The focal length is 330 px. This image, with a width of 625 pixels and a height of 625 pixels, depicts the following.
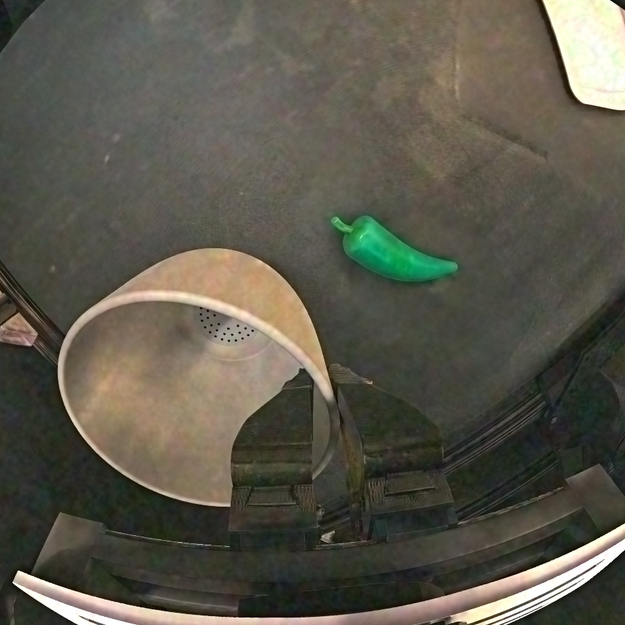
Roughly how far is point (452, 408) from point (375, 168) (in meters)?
0.235

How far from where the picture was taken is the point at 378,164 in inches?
7.87

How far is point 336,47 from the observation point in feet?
0.535

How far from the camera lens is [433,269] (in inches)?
8.46

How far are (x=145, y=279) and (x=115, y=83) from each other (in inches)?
6.66

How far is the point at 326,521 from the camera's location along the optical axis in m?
0.362

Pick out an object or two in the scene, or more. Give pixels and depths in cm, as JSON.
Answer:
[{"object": "green pepper", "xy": [375, 247], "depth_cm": 19.5}]

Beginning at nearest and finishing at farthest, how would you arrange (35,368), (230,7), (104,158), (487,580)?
(487,580)
(230,7)
(104,158)
(35,368)

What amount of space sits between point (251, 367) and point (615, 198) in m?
0.370

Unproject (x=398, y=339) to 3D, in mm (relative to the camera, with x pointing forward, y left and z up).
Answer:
(260, -70, -21)

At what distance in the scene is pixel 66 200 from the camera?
0.190 meters

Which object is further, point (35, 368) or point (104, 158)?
point (35, 368)

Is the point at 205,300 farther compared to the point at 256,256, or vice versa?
the point at 256,256

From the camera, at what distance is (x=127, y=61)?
0.500 ft

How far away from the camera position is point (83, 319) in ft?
0.319

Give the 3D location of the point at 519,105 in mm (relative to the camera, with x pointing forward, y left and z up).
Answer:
(180, -157, 154)

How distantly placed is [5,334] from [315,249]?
0.274 meters

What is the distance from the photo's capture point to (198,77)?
16.6 cm
